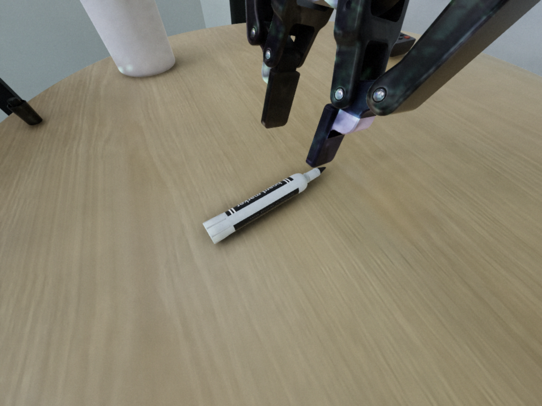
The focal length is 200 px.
Taking depth into account, the white marker at (297,181) and the black marker cap at (30,119) are 33 cm apart.
Seen from the camera, the white bottle at (140,19) lies at a depth of 27 cm.
Checking the black marker cap at (30,119) against the white marker at (297,181), the one with less depth is the white marker.
The camera sees pixel (484,229) at a depth of 16 cm.
Between pixel (400,137) and pixel (199,344), the one closer to the camera is pixel (199,344).
Looking through the camera, pixel (528,303) is about 13 cm away.
The distance between the lens and pixel (514,326) is 13 cm.
As far as I can tell, pixel (510,311) is 13 cm from the camera.
